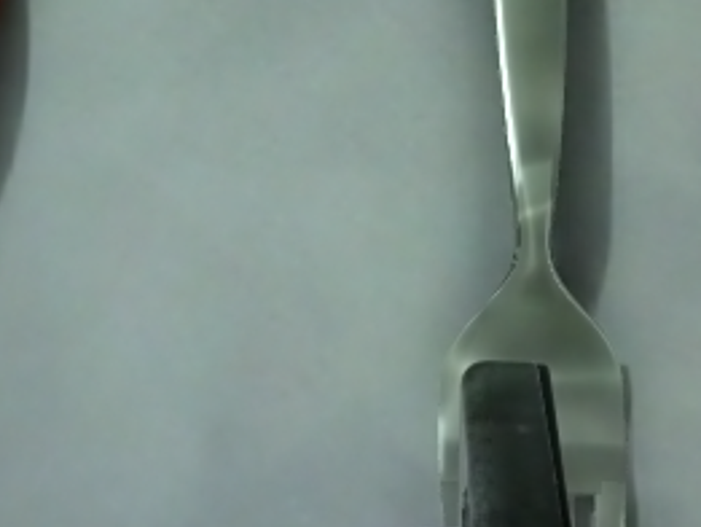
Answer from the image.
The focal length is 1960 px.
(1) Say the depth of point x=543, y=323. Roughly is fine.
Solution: Maybe 25 cm.
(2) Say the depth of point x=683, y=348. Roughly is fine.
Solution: Maybe 25 cm.
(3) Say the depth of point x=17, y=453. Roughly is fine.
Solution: Maybe 25 cm.
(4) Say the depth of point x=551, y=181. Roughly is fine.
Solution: Maybe 25 cm.
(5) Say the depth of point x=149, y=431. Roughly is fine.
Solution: Maybe 25 cm.
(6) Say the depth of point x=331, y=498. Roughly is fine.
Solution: Maybe 25 cm.
